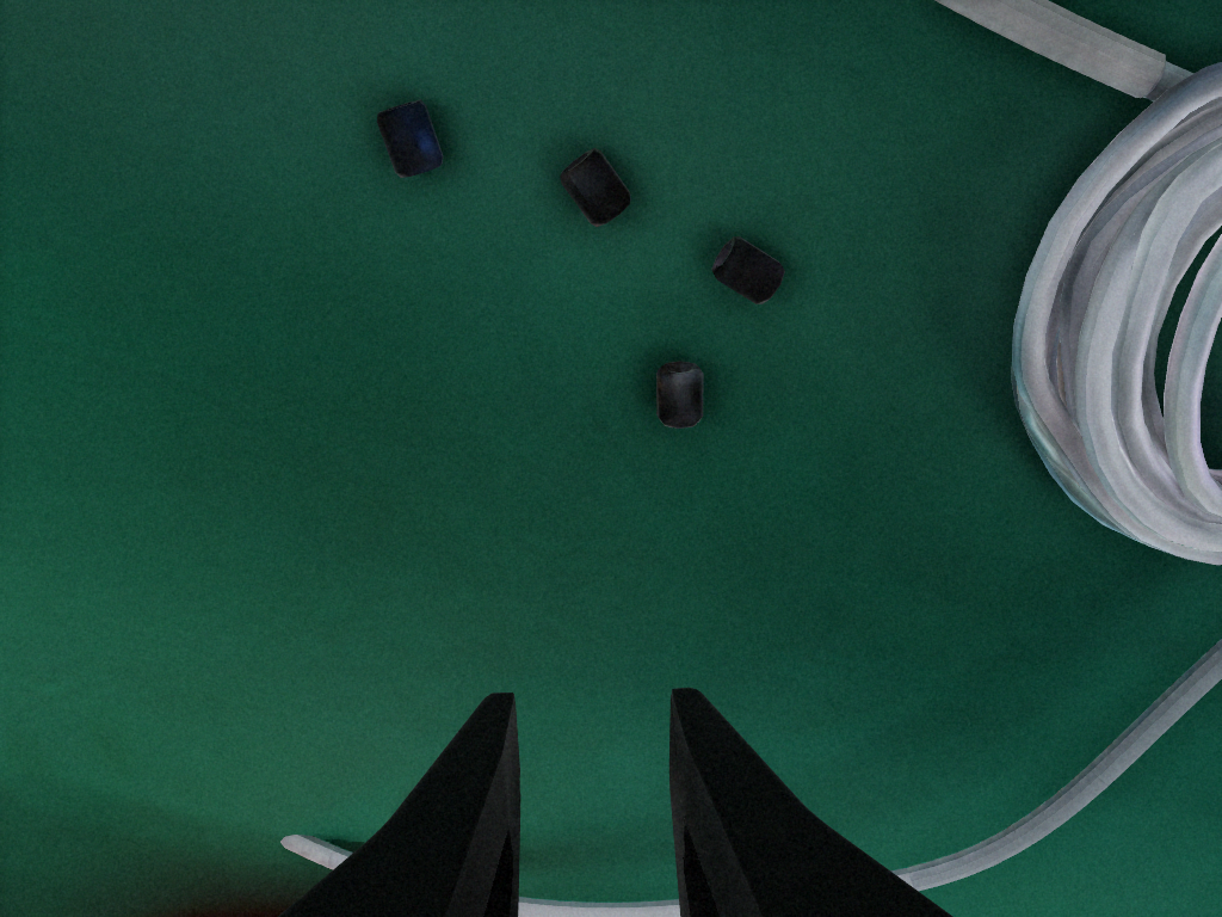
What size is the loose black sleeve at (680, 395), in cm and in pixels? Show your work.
Real size ~ 1.1 cm
Opposite edges: (680, 360), (680, 428)
Size in pixels = 428 - 360 = 68 px
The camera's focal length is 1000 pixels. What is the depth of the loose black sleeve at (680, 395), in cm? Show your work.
Distance = focal length * real size / size in pixels = 1000 * 1.1 / 68 = 16.2 cm
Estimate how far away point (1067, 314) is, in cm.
13.8
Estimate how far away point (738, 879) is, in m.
0.072
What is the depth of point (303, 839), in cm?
20.0
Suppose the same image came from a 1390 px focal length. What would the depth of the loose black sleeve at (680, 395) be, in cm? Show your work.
Distance = focal length * real size / size in pixels = 1390 * 1.1 / 68 = 22.5 cm
